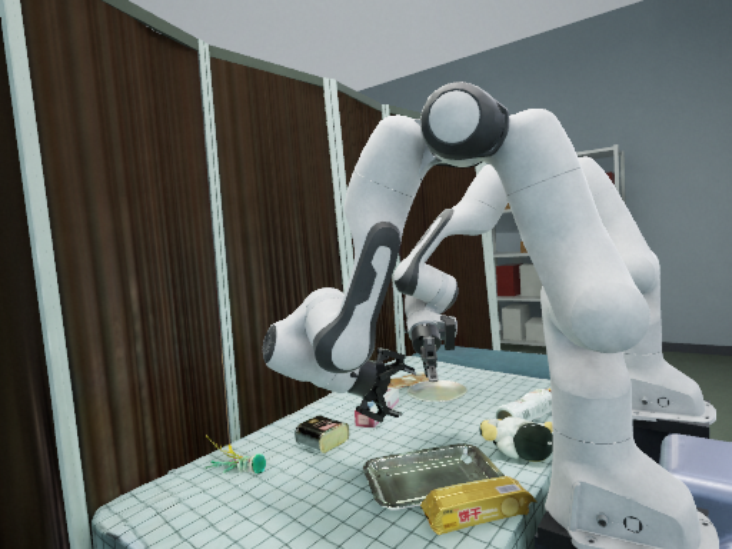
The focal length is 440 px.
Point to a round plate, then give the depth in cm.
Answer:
[433,392], 101.3 cm

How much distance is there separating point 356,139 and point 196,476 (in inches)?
47.62

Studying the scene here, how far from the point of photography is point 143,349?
0.956 meters

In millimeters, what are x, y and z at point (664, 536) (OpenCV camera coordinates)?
(399, 352, 595)

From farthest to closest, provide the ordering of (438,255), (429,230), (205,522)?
1. (438,255)
2. (429,230)
3. (205,522)

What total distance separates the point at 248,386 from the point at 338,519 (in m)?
0.605

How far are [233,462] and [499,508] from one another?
1.836ft

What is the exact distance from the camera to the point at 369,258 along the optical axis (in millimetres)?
680

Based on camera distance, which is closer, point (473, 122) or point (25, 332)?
point (473, 122)

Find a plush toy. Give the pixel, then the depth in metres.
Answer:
[531, 449], 0.876 metres

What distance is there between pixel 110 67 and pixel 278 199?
54.1cm

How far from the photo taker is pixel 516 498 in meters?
0.733

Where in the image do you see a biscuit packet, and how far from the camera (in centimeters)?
(439, 511), 70.4 centimeters

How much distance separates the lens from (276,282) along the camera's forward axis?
1.339 m

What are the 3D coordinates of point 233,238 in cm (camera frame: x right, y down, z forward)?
(-37.0, -10.2, 124.4)

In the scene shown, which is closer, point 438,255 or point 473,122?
point 473,122

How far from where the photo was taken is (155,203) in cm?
101.0

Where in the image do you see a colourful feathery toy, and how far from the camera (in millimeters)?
(258,462), 934 millimeters

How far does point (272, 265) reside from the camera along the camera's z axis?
132.7cm

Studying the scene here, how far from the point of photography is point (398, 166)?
2.240ft

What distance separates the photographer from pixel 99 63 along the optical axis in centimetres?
88.1
